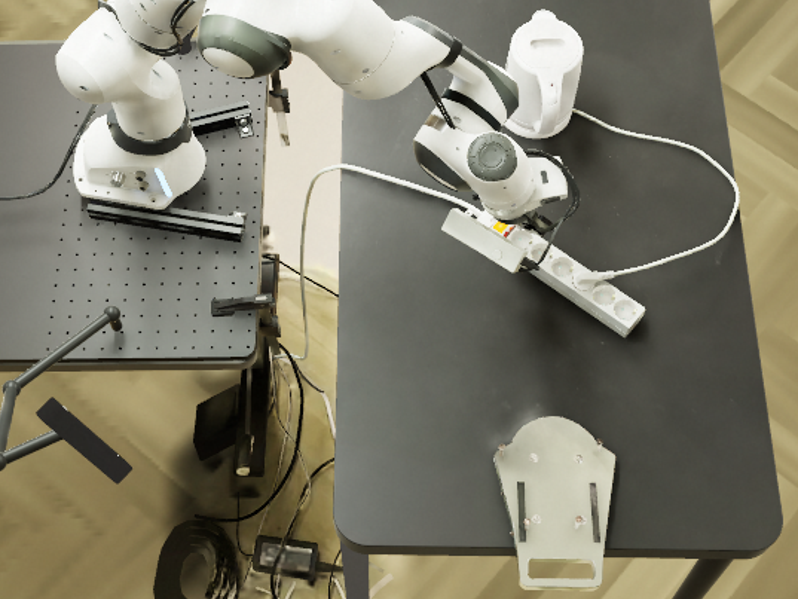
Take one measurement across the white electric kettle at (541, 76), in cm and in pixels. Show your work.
True size ≈ 19.9 cm
Edge pixels: (529, 129), (555, 16)
Size in the image = √((555 - 529)² + (129 - 16)²) = 116 px
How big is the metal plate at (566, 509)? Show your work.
True size ≈ 27.9 cm
Edge pixels: (551, 589), (555, 416)
Size in the image = √((555 - 551)² + (589 - 416)²) = 173 px
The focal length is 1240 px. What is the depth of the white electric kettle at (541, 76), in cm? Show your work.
Distance = focal length · true size / size in the image = 1240 · 19.9 / 116 = 212.7 cm
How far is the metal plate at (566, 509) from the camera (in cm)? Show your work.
Distance = focal length · true size / size in the image = 1240 · 27.9 / 173 = 200.0 cm
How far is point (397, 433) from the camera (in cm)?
198.6
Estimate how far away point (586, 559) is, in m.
1.871
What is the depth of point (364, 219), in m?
2.162
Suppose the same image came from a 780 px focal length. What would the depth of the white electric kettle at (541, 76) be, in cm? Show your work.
Distance = focal length · true size / size in the image = 780 · 19.9 / 116 = 133.8 cm
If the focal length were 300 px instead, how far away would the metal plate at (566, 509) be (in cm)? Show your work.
Distance = focal length · true size / size in the image = 300 · 27.9 / 173 = 48.4 cm
